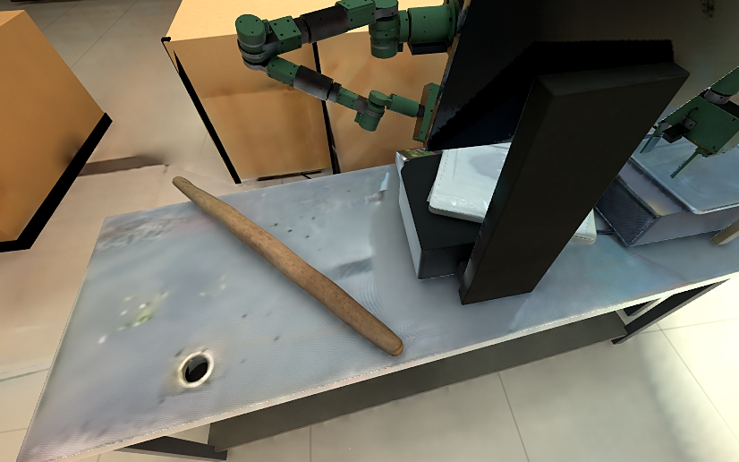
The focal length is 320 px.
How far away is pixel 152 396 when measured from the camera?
66.3 centimetres

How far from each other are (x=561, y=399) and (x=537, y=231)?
1144 millimetres

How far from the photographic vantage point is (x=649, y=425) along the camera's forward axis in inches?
48.72

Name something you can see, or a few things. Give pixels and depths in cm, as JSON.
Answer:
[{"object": "pale weighing pan", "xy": [463, 215], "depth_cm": 70.9}, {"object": "long brown yam root", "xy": [215, 207], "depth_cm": 88.1}, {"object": "black electronic machine", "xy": [573, 57], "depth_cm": 32.9}]

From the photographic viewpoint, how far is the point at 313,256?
841 millimetres

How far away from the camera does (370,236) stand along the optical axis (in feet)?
2.853

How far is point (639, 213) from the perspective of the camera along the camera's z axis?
75.1 centimetres

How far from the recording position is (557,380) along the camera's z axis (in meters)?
1.351

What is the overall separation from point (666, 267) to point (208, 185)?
2317mm

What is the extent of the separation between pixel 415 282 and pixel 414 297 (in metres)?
0.040

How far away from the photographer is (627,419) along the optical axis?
1254 mm

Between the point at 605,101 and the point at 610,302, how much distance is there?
1.863 feet

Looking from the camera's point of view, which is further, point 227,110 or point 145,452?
point 227,110

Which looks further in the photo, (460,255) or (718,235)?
(718,235)

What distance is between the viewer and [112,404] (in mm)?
659

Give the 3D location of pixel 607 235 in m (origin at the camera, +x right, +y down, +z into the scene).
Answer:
(0.631, 0.009, 0.835)

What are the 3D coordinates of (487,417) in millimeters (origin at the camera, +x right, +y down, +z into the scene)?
(469, 736, 1289)

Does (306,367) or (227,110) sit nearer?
(306,367)
